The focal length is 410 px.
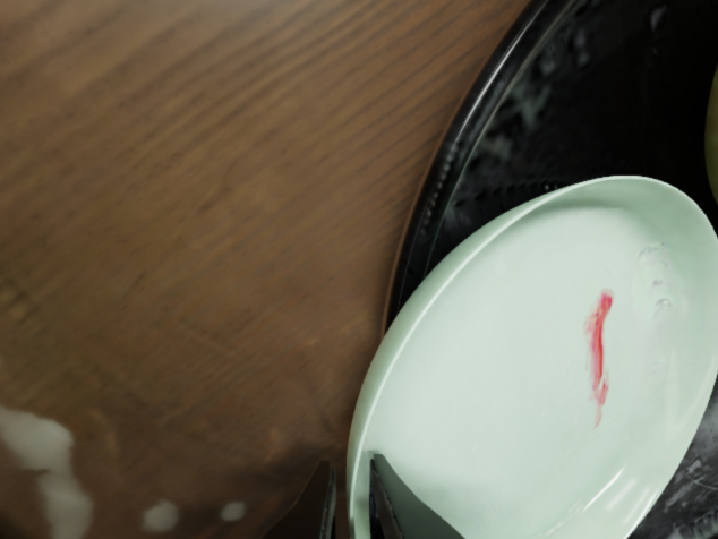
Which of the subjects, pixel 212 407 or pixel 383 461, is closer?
pixel 383 461

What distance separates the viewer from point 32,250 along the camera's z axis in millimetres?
117

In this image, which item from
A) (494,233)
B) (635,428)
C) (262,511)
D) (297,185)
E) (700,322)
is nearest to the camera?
(494,233)

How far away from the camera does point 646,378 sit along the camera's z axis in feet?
0.684

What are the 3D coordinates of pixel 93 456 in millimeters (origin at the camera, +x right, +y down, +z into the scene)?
(-97, 68, 141)

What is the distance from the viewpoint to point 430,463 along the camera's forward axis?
0.509 feet

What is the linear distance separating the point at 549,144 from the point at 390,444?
4.84 inches

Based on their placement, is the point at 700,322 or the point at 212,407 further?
the point at 700,322

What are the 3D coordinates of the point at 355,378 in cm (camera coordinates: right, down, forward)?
(-0.2, 4.4, 16.5)

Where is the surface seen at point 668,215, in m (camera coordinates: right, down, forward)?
(0.115, -0.020, 0.162)

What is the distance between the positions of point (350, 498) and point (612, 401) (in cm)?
14.8

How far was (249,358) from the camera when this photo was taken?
0.148 metres

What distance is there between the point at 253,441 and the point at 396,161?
4.73 inches

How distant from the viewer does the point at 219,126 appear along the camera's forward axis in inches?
4.85

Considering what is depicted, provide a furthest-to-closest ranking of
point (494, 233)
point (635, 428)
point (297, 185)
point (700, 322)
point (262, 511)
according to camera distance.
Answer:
1. point (635, 428)
2. point (700, 322)
3. point (262, 511)
4. point (297, 185)
5. point (494, 233)

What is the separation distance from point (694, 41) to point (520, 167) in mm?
80

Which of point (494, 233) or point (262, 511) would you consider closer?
point (494, 233)

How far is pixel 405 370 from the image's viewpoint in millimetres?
138

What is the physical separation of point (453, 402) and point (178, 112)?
0.134 m

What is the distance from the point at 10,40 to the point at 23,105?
0.62 inches

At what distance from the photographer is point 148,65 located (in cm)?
11.3

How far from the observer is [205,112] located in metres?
0.121

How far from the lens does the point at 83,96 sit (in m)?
0.110
